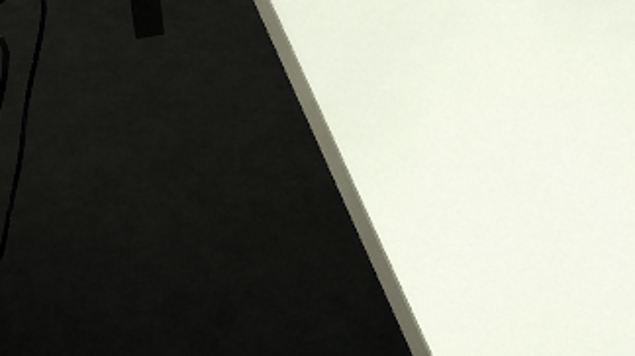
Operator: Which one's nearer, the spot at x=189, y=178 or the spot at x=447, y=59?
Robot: the spot at x=447, y=59
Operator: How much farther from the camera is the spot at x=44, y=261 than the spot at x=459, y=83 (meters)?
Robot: 1.04 m
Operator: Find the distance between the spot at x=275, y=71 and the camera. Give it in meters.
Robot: 2.40 m
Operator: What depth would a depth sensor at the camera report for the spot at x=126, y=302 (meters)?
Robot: 2.17 m
